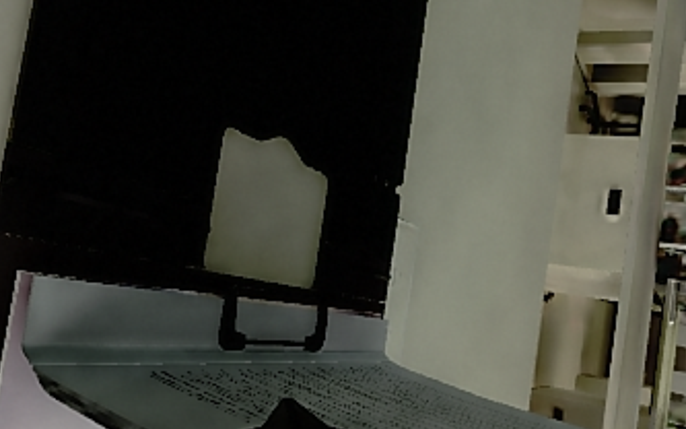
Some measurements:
Point (x=151, y=302) further away than point (x=476, y=23)? Return a boolean.
Answer:
False
Give me the depth of point (x=384, y=403). Answer in m.
Answer:
0.326 m.
Tell me the distance from the viewpoint to point (x=244, y=9). Answer in m.
Answer:
0.312 m.
Depth reading at point (x=353, y=229)? Answer in m.
Answer:
0.437 m.
How much distance separates the camera from point (x=338, y=366)? Answer in m.
Answer:
0.386 m.
Depth reading at point (x=262, y=207)? Answer in m.
Answer:
0.345 m.
How far off is point (x=151, y=302) from point (x=262, y=207)? Answer in m.
Answer:
0.100 m.
how far away is point (x=338, y=366) from point (x=353, y=229)
Answer in m.
Answer:
0.085 m.
